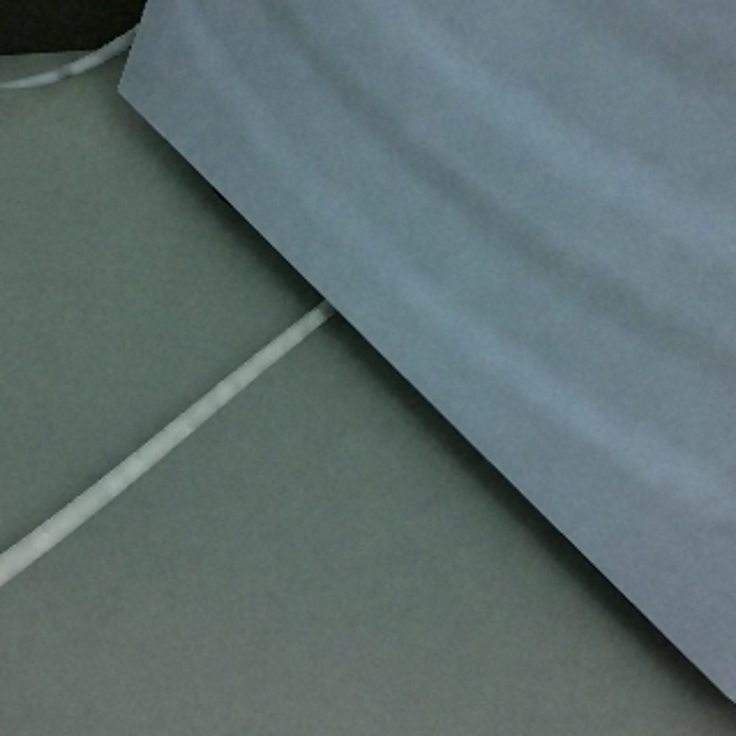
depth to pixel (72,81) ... 52.4 centimetres
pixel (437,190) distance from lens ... 39.3 centimetres
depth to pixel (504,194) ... 37.3 centimetres
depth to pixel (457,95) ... 37.1 centimetres
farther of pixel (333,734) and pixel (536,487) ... Pixel (536,487)
